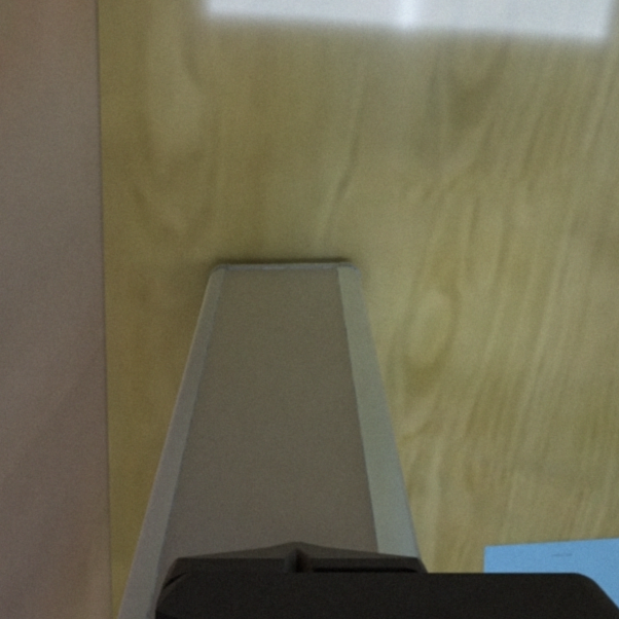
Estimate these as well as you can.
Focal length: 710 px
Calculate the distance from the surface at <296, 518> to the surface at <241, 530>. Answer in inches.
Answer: 0.7
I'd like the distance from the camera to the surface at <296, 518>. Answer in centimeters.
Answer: 22.1
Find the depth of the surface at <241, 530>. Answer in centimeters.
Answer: 21.6
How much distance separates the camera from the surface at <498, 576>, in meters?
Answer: 0.116
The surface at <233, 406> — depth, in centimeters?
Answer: 27.5
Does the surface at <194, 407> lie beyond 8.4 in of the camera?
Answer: yes
